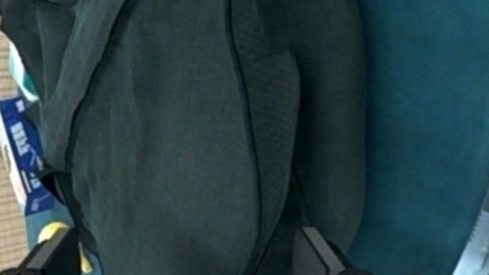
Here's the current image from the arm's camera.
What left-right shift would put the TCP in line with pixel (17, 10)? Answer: Left by 17 centimetres.
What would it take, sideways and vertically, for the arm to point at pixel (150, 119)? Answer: Left by 2 centimetres and up by 5 centimetres.
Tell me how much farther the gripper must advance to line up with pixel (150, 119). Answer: 5 centimetres.
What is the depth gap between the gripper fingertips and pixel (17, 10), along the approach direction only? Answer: 23 centimetres.
